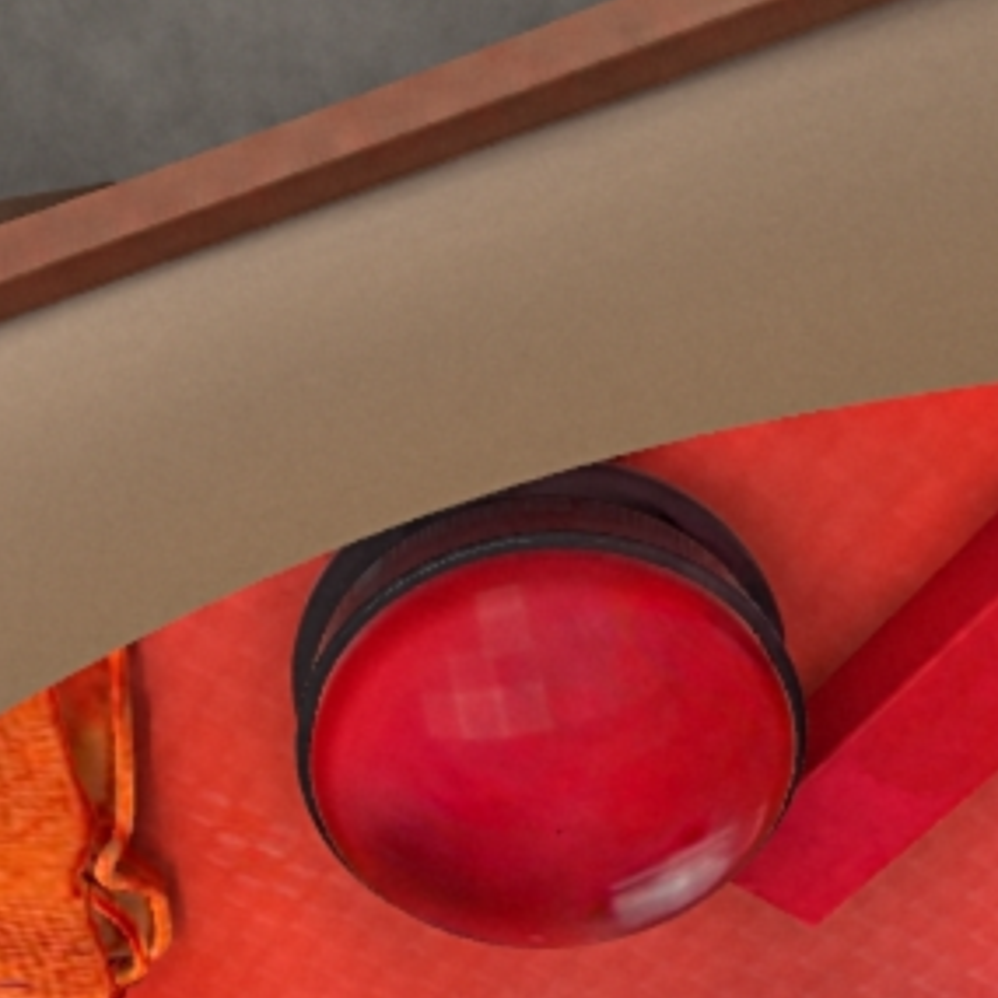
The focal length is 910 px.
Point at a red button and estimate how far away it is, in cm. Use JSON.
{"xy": [506, 681], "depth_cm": 11.8}
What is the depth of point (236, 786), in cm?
17.0
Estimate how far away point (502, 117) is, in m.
0.170
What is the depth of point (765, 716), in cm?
12.4
